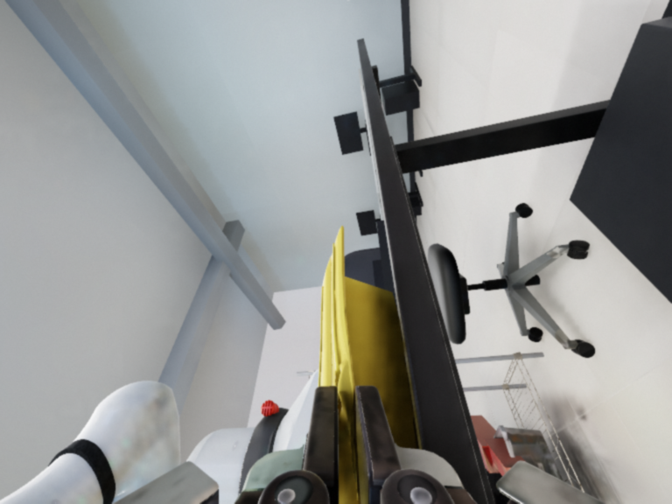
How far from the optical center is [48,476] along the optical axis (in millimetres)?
313

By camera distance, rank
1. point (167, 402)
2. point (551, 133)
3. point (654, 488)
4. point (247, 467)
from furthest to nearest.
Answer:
point (654, 488) > point (551, 133) > point (167, 402) > point (247, 467)

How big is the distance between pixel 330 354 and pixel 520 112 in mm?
1683

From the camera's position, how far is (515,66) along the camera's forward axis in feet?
4.372

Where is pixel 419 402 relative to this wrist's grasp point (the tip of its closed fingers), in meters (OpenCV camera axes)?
(0.030, 0.009, 0.022)

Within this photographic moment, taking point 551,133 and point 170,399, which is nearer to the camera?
point 170,399

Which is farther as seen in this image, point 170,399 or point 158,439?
point 170,399

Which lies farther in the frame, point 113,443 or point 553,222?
point 553,222

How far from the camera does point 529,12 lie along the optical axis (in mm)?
1167

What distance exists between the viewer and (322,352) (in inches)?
5.18

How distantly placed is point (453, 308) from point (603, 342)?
1.689 ft

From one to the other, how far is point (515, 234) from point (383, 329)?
4.901 feet

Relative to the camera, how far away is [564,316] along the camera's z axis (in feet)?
4.080

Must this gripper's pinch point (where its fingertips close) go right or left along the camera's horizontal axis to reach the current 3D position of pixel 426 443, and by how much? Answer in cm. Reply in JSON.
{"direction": "right", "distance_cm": 3.0}

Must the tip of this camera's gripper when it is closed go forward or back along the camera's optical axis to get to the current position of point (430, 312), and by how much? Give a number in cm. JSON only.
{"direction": "forward", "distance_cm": 4.9}

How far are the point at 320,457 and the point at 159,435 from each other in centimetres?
46.2

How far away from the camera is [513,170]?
1508 mm

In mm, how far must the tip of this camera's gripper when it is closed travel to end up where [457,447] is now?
45

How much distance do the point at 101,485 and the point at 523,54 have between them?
1.845 meters

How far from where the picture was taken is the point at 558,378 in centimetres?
137.0

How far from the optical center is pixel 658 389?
0.835m

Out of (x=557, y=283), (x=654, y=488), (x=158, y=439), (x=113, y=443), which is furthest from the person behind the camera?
(x=557, y=283)

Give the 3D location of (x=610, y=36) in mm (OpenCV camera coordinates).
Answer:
(797, -627, 817)

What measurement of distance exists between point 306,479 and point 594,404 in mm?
1613

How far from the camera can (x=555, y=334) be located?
115.0cm

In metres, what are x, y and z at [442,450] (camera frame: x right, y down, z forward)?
(0.038, 0.072, 0.102)

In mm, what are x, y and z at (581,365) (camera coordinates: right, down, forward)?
(1029, 475, 1179)
